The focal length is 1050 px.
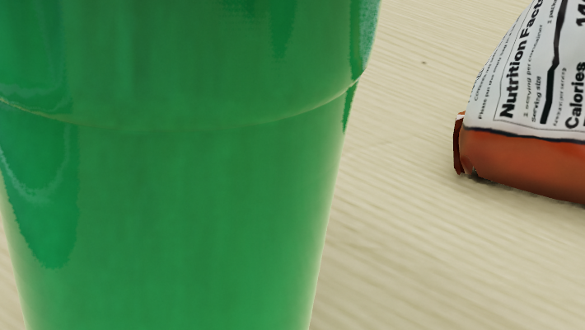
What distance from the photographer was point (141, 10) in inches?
6.39

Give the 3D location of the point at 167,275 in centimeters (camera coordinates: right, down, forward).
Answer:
(-2.3, 2.0, 19.3)

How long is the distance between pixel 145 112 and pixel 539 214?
0.627 ft

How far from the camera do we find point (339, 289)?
0.289 m

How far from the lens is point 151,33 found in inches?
6.47

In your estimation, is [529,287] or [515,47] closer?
[529,287]

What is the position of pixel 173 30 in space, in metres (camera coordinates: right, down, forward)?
(-0.018, -0.021, 0.164)

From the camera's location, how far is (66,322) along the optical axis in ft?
0.673

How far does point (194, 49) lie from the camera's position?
0.167 metres

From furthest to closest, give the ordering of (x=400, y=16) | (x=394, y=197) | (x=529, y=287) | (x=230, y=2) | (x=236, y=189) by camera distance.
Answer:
(x=400, y=16), (x=394, y=197), (x=529, y=287), (x=236, y=189), (x=230, y=2)

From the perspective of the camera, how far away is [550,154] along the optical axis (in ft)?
1.081

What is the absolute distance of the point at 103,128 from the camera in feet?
0.576

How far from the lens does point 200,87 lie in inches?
6.71

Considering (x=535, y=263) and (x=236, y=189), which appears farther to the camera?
(x=535, y=263)

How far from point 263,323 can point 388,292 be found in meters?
0.087

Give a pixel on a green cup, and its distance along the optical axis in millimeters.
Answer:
[140, 326], 199 millimeters

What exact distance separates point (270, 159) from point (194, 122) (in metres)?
0.018

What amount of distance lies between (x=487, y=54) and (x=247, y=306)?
0.921 feet
